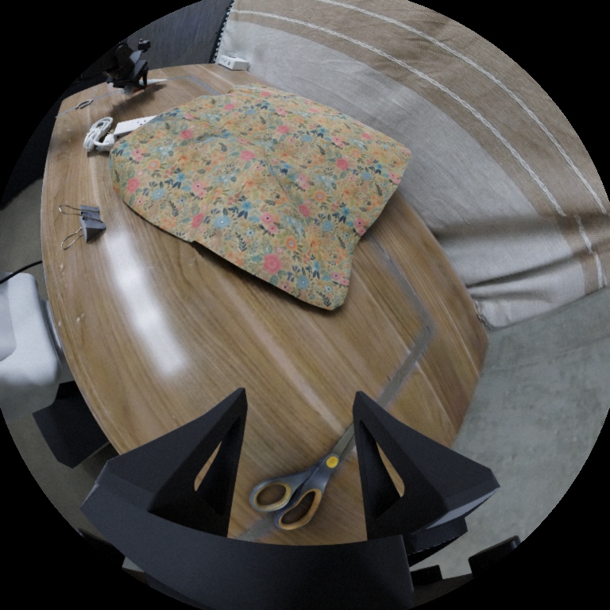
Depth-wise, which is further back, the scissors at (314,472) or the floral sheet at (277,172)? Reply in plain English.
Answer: Looking at the scissors at (314,472) and the floral sheet at (277,172), the one further back is the floral sheet.
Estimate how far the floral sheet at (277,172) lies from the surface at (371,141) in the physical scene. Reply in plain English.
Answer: Between the surface at (371,141) and the floral sheet at (277,172), the distance is 8.6 inches.
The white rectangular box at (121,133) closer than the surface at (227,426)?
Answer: no
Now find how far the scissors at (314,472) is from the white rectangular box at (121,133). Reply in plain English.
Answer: The white rectangular box at (121,133) and the scissors at (314,472) sit about 21.9 inches from each other.
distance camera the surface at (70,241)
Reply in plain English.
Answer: The surface at (70,241) appears at a camera distance of 6.6 inches.
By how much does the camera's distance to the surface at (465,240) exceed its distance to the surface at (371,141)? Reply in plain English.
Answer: The extra depth of the surface at (465,240) over the surface at (371,141) is 4.4 inches.
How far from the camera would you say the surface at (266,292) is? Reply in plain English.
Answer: The camera is separated from the surface at (266,292) by 10.4 inches.
